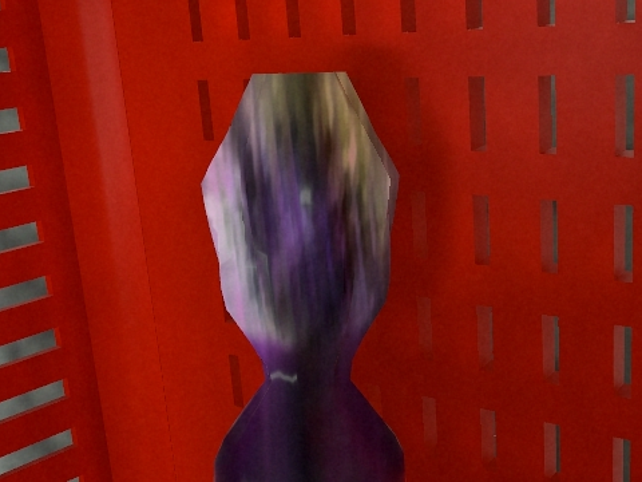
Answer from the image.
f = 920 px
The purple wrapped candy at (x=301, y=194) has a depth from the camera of 83 millimetres.
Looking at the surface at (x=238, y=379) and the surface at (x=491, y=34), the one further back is the surface at (x=238, y=379).
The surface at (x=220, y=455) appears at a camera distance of 90 millimetres.
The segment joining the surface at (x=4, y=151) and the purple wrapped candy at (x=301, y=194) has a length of 50 millimetres.
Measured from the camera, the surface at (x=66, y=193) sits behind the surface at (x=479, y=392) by 23 millimetres.
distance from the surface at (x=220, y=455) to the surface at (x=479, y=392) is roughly 29 millimetres
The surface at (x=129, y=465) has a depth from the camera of 134 millimetres.
